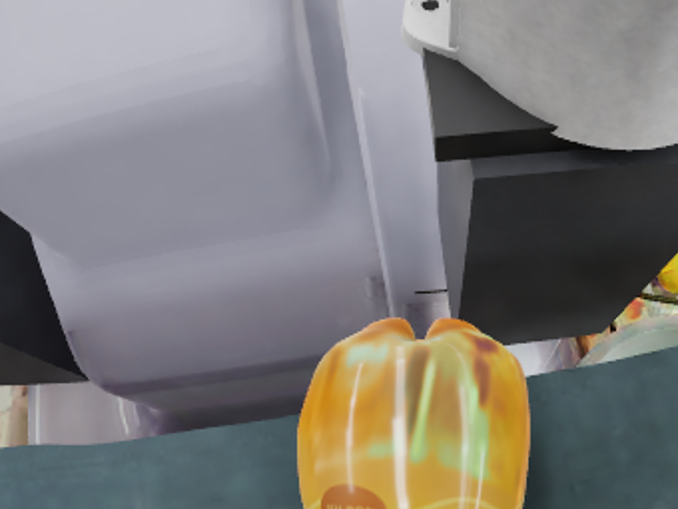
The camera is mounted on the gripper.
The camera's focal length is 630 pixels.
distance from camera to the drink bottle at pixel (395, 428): 0.158 metres
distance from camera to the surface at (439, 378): 0.162 metres
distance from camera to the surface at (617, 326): 0.661 metres
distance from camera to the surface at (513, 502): 0.162 metres
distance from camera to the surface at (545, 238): 0.325 metres
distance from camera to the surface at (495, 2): 0.217 metres
